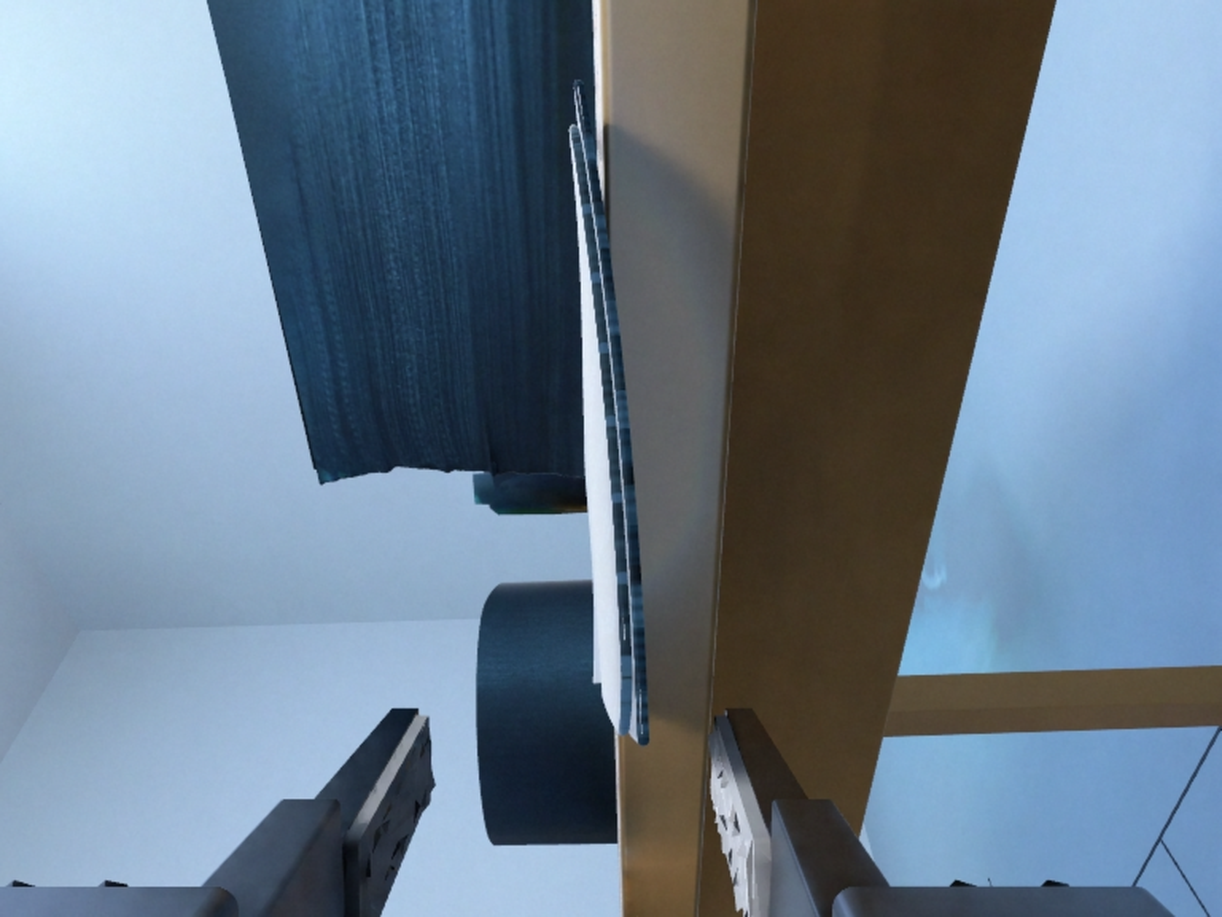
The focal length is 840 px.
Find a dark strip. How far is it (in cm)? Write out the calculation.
Position in the image: (622, 572)
Edges: (597, 165), (622, 735)
Apparent size = √((622 − 597)² + (735 − 165)²) = 571 px
Actual size ≈ 8.0 cm
Depth = focal length × actual size / apparent size = 840 × 8.0 / 571 = 11.8 cm
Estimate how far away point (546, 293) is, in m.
0.481
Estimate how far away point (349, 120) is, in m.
0.432
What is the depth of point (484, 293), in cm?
48.1
